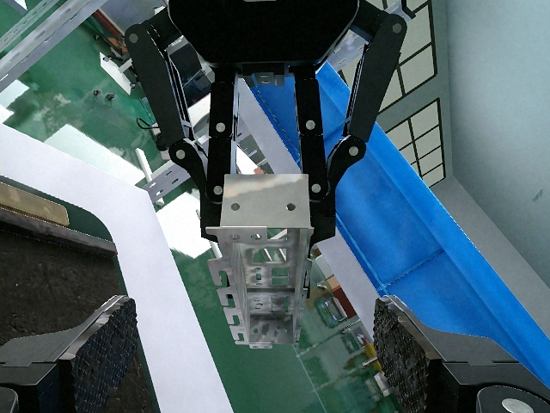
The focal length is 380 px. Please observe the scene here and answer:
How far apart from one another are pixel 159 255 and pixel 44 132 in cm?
129.3

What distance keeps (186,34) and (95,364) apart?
0.123 metres

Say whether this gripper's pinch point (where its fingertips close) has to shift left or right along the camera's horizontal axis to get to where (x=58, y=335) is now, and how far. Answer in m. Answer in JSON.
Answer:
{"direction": "left", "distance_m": 0.038}

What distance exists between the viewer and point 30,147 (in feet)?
2.164

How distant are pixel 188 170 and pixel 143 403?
1.135 ft

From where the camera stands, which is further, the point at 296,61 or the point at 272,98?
the point at 272,98

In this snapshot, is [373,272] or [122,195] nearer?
[373,272]

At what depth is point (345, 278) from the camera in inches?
11.48

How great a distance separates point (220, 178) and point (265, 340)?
0.103 metres

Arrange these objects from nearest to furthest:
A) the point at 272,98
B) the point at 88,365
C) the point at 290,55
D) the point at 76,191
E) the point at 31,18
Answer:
1. the point at 88,365
2. the point at 290,55
3. the point at 272,98
4. the point at 76,191
5. the point at 31,18

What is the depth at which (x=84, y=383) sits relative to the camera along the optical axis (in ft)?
0.240

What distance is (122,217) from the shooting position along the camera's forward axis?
2.595ft

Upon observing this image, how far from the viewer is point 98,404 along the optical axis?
0.261 ft

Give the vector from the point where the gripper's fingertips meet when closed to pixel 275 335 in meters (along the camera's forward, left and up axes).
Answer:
(0.107, -0.006, -0.042)

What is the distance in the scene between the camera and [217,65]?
15.6cm

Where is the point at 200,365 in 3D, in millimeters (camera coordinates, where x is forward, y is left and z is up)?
(730, 143, -305)

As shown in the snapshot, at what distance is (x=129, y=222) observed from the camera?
0.803 meters

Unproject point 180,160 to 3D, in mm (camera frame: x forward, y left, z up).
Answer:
(162, 41, 20)

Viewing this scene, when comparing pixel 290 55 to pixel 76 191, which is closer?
pixel 290 55

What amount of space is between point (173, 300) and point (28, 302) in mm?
438

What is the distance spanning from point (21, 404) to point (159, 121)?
0.120 m

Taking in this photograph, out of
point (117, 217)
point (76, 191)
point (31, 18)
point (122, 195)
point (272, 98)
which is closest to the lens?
point (272, 98)

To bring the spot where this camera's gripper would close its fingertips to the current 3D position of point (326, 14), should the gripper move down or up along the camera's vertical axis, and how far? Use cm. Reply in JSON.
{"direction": "up", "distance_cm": 10.5}

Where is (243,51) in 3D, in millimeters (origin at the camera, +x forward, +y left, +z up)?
(149, 12, 61)

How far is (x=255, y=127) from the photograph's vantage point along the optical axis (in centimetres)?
35.9

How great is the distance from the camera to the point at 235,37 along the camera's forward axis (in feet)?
0.488

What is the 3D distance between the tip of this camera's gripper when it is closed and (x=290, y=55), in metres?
0.099
